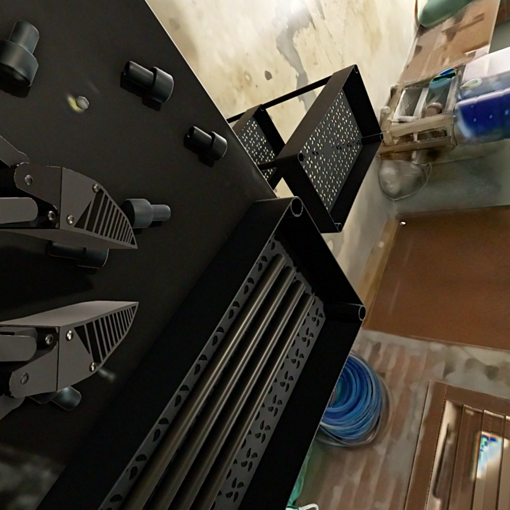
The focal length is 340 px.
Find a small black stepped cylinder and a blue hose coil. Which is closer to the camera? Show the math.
Small black stepped cylinder: at (163, 86), depth ≈ 24.0 cm
Blue hose coil: at (354, 380), depth ≈ 164.1 cm
Depths: 24.0 < 164.1
Closer: small black stepped cylinder
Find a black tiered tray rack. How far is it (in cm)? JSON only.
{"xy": [360, 107], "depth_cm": 77.4}
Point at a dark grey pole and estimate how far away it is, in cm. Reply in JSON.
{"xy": [218, 432], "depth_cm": 29.4}
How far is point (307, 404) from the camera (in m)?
0.361
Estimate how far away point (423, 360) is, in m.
1.590
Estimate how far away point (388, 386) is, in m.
1.607
